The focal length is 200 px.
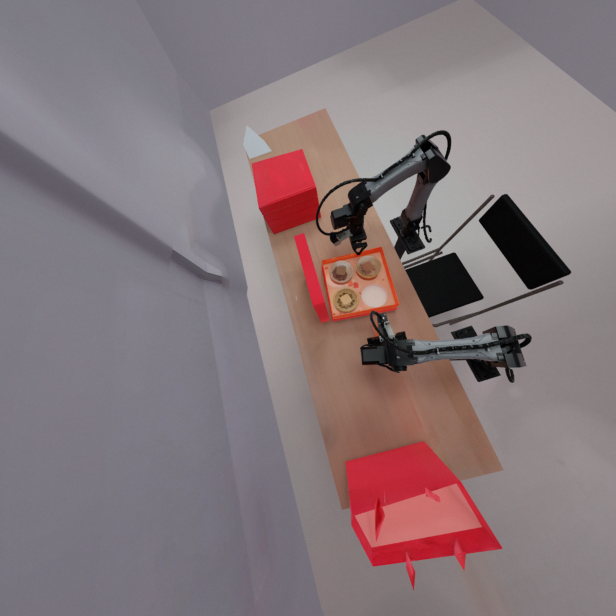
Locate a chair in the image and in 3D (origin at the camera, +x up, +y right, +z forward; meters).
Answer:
(515, 241), at (0.312, 0.975, 0.952)

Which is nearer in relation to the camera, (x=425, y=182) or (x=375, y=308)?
(x=425, y=182)

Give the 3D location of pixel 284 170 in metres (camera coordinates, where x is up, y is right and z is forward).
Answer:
(0.679, -0.117, 1.002)

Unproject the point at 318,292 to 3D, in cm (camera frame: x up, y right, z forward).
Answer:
(5.3, 3.7, 70.5)

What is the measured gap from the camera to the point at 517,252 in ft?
3.152

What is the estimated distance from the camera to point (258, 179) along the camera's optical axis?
1.014m

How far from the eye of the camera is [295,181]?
3.188 ft

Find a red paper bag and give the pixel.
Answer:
(432, 518)

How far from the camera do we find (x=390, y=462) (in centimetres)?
69.2

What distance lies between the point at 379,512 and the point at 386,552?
100mm

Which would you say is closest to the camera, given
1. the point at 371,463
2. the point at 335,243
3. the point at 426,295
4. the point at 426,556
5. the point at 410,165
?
the point at 426,556

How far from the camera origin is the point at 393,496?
0.523 m

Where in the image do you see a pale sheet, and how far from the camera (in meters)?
[252, 145], 1.375 meters

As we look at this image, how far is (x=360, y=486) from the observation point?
2.020ft

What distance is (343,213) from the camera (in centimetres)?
75.1

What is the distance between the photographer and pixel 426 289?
1270 mm

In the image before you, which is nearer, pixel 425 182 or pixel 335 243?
pixel 425 182

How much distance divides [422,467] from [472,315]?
98.5 centimetres

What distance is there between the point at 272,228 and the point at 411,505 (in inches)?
49.57

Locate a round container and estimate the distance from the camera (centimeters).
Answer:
(364, 269), 92.1 centimeters

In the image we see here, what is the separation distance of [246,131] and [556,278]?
1932 mm
